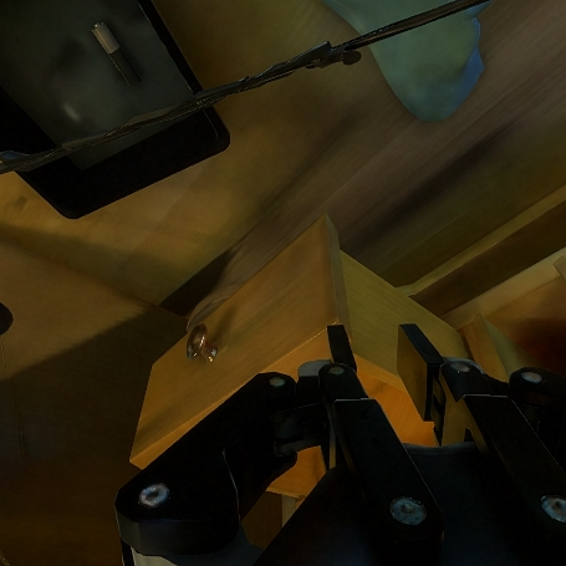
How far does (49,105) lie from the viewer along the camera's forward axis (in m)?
0.344

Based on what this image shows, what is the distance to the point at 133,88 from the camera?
1.103 feet

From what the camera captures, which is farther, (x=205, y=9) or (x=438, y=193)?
(x=438, y=193)

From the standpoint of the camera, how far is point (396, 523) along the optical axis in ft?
0.217

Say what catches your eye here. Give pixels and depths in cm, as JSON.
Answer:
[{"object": "small battery", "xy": [111, 44], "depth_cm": 30.5}]

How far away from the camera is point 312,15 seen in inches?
11.96

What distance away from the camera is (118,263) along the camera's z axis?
47.8cm

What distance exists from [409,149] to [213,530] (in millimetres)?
373

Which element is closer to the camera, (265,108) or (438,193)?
(265,108)

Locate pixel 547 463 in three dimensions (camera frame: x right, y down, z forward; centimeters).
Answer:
(5.1, 3.5, 7.8)

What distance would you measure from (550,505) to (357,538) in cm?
3.3

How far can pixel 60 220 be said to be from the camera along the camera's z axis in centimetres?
43.3

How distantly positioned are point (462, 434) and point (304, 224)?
1.168ft

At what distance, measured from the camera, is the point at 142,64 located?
0.323 meters

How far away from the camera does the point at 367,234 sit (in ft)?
1.491

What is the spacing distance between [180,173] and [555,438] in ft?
1.181

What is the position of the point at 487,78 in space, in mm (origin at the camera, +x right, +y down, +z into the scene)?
(166, -165, 338)

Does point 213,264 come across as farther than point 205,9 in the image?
Yes
